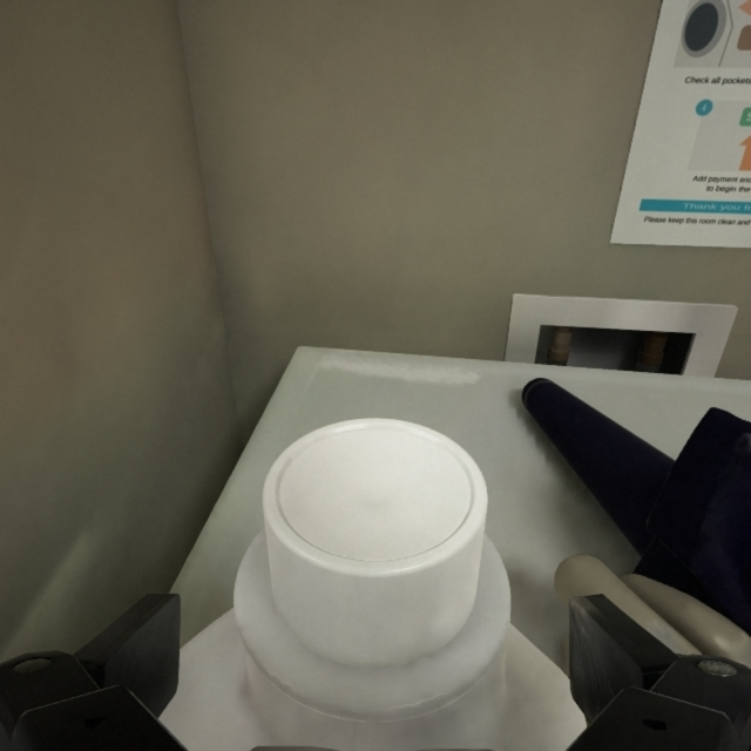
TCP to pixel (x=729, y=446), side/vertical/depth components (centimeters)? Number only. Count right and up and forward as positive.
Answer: 19.4, 2.8, 18.7
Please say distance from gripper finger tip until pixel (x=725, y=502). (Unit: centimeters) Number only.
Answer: 26.9
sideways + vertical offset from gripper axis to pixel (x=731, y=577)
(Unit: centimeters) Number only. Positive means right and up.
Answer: 19.0, -4.1
